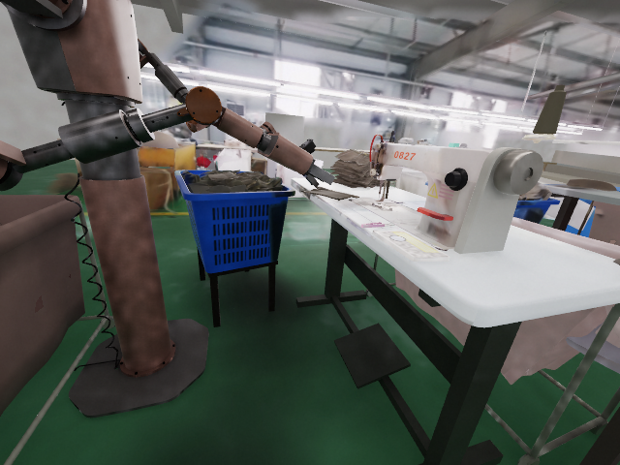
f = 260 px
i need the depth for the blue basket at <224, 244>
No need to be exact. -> Looking through the camera, the blue basket at <224, 244> is about 120 centimeters away.
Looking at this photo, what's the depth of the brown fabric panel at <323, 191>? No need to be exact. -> The brown fabric panel at <323, 191> has a depth from the camera of 110 centimeters.
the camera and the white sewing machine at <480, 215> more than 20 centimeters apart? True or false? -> true
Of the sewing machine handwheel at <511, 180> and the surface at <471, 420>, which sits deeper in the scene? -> In terms of distance to the camera, between the sewing machine handwheel at <511, 180> and the surface at <471, 420> the larger belongs to the surface at <471, 420>.
